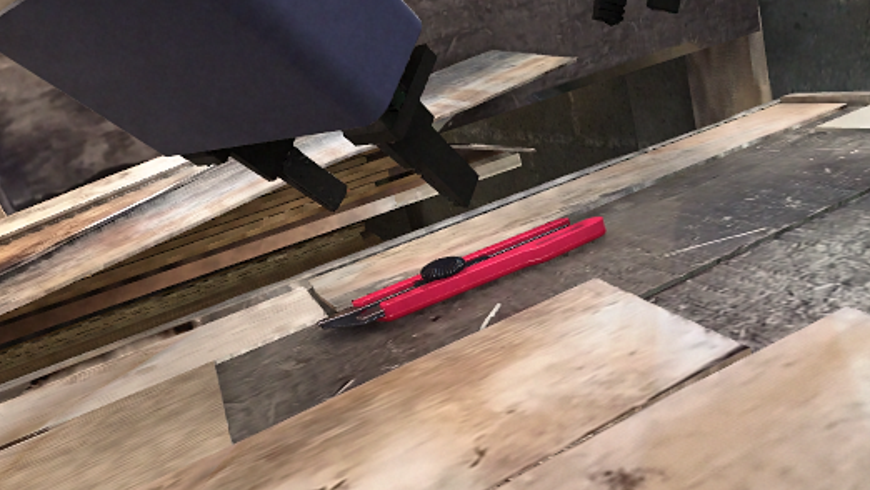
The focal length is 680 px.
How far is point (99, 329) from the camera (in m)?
1.88
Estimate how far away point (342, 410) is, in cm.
25.2
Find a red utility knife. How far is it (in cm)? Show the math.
Position in the image: (500, 260)
Opposite edges: (321, 326), (603, 217)
Span in the image = √((603 - 321)² + (326 - 217)²) = 302 px
Physical span ≈ 15.9 cm
Depth = focal length · physical span / span in the image = 680 · 15.9 / 302 = 35.8 cm
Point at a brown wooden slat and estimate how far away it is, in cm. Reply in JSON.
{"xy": [134, 199], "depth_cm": 43.1}
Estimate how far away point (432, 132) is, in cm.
27.1
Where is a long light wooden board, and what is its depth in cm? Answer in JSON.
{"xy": [112, 385], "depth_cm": 34.3}
